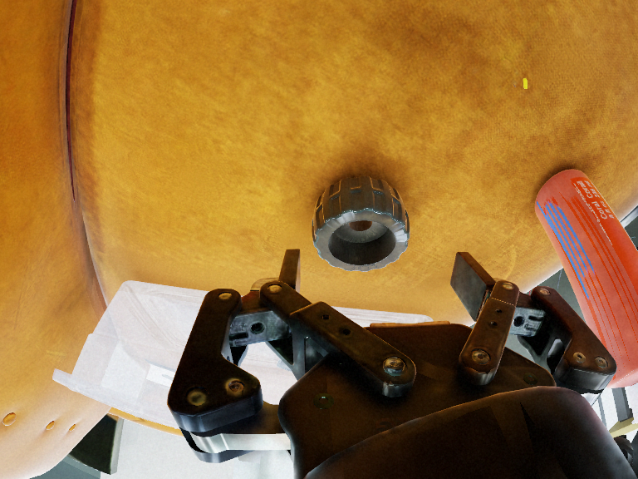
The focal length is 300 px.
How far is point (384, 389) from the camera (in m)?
0.067
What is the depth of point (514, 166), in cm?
16.3
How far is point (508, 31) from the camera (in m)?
0.103
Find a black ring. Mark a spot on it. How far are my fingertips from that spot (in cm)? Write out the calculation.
Where the fingertips would meet: at (373, 258), depth ≈ 17.0 cm
Black ring: at (358, 213), depth ≈ 16.0 cm
Ahead = object depth - fingertip depth = 16.0 - 17.0 = -1.0 cm
Right of the fingertips ≈ -1.0 cm
Down from the fingertips ≈ -2.5 cm
Total distance = √(ahead² + right² + down²) = √((-1.0)² + (-1.0)² + (-2.5)²) = 2.9 cm
